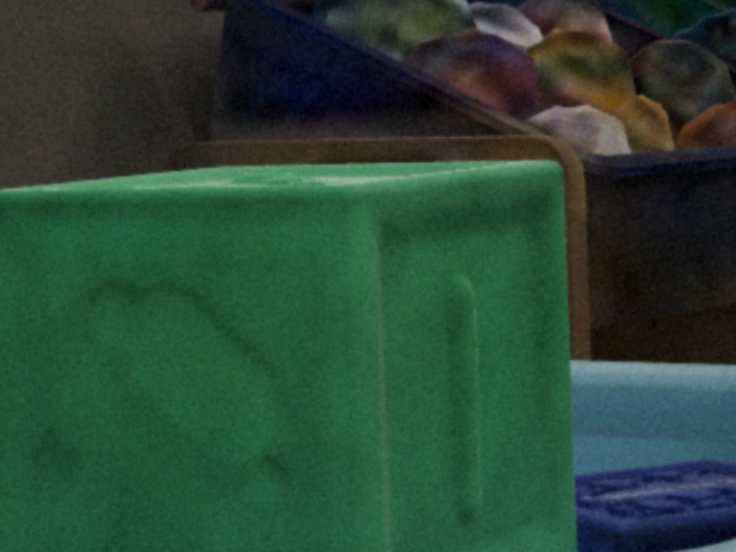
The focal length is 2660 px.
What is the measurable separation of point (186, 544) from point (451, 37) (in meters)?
1.331

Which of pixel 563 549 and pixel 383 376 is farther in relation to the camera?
pixel 563 549

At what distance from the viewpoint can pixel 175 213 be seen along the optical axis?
30.9 centimetres

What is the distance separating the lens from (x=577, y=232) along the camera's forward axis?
148.3 cm

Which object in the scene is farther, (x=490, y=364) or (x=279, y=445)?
(x=490, y=364)

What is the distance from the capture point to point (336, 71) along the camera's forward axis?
1615mm

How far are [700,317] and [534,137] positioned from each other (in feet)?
1.962

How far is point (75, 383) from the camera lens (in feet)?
1.051

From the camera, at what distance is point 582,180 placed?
4.876 ft

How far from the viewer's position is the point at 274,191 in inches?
11.92

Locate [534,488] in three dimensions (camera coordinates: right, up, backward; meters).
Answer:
(0.021, -0.027, -0.339)

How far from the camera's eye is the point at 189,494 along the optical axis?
0.313 metres

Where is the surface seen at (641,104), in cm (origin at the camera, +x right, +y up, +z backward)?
(17.0, 10.6, -164.7)

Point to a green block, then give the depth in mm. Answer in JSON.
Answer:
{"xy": [355, 459], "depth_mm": 300}

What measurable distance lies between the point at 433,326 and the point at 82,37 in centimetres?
135.0

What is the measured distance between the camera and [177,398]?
31.1cm

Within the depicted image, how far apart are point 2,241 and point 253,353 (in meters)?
0.037

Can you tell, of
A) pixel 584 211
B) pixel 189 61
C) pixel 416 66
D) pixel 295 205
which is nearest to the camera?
pixel 295 205
